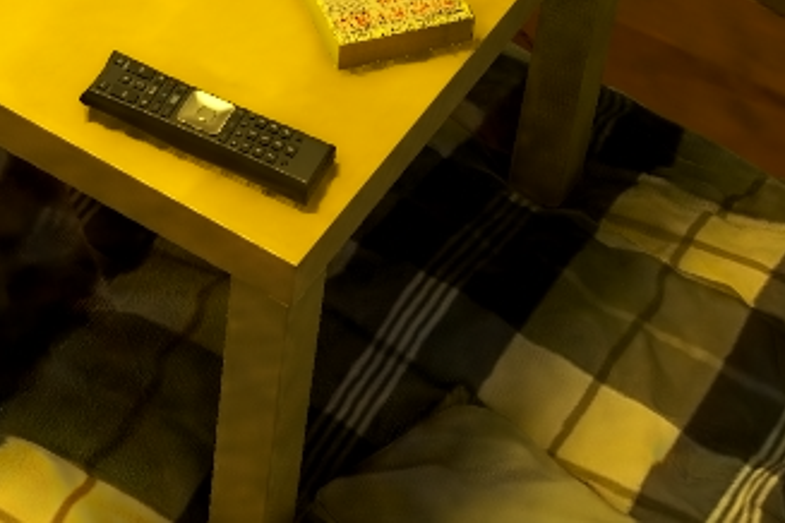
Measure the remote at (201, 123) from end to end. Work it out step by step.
Physical span ≈ 18.1 cm
Edges: (96, 78), (323, 177)
Apparent span = √((323 - 96)² + (177 - 78)²) = 248 px
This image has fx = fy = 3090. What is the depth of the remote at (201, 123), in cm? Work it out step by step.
Depth = focal length × physical span / apparent span = 3090 × 18.1 / 248 = 225.5 cm
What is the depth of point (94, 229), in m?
2.700
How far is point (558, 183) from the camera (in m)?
2.743
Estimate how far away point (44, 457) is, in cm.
253.5
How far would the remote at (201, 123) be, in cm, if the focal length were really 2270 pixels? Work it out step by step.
Depth = focal length × physical span / apparent span = 2270 × 18.1 / 248 = 165.7 cm
